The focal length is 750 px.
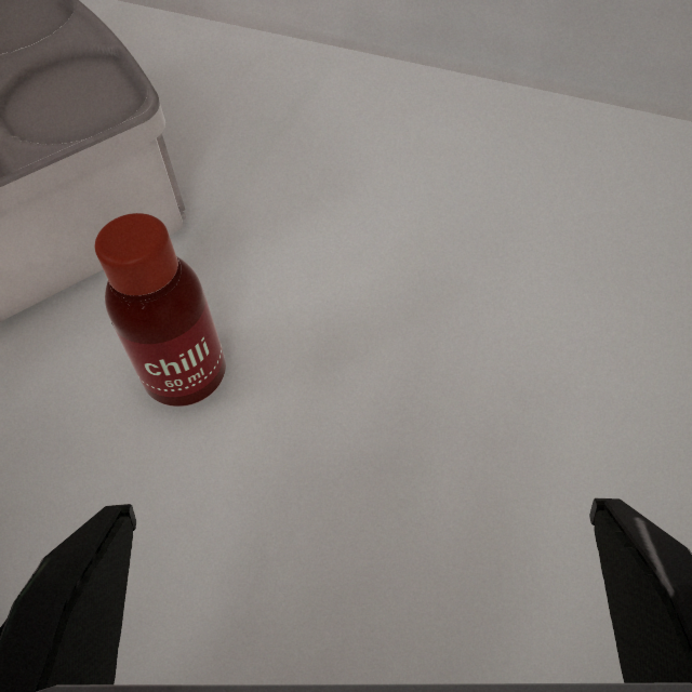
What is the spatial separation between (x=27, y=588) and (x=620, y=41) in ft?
1.65

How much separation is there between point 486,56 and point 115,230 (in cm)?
34.2

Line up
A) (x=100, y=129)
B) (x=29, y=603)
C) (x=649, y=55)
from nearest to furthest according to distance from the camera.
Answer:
(x=29, y=603)
(x=100, y=129)
(x=649, y=55)

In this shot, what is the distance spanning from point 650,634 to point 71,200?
35.5 cm

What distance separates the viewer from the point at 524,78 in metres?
0.54

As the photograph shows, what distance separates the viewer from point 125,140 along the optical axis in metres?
0.38

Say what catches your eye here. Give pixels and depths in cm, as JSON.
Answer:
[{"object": "small red bottle", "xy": [158, 332], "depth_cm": 32.5}]

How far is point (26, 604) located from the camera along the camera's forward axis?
0.345 feet

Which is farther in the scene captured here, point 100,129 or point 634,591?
point 100,129

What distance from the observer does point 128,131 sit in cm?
38.0

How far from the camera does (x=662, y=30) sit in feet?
1.56

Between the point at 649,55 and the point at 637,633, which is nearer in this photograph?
the point at 637,633

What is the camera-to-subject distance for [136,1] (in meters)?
0.63

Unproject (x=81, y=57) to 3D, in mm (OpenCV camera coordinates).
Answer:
(-150, -163, 423)

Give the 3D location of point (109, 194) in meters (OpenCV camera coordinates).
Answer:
(-0.126, -0.081, 0.399)

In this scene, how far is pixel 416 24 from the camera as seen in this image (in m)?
0.54

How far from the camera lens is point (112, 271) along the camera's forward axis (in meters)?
0.30

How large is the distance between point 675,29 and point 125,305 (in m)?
0.38
